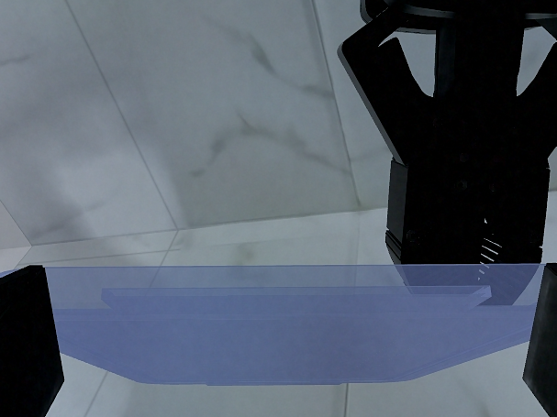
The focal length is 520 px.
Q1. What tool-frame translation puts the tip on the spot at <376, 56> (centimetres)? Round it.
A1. 3 to the right, then 4 up, then 9 forward

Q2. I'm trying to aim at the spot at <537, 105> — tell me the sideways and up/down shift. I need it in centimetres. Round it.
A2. 9 to the right, then 2 up

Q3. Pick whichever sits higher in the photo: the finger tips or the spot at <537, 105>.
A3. the spot at <537, 105>

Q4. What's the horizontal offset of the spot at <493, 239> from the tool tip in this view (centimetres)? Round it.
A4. 8 to the right

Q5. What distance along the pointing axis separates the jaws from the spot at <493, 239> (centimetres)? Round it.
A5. 7

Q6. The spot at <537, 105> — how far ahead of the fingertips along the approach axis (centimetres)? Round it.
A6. 9

